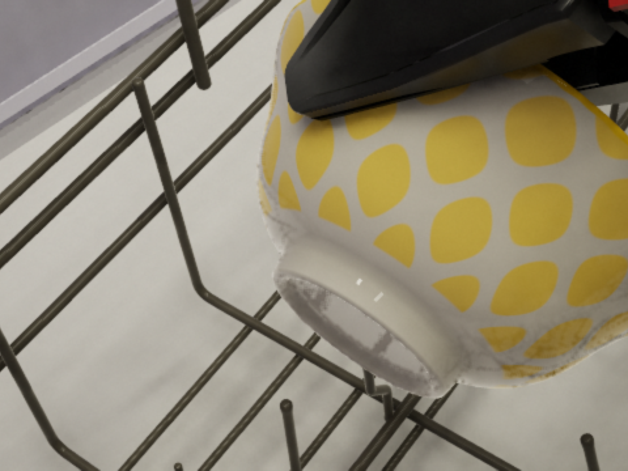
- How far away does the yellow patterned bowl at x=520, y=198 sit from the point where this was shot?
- 0.267 metres
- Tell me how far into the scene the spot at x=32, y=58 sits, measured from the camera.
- 0.662 metres
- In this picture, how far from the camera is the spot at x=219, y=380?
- 0.543 metres
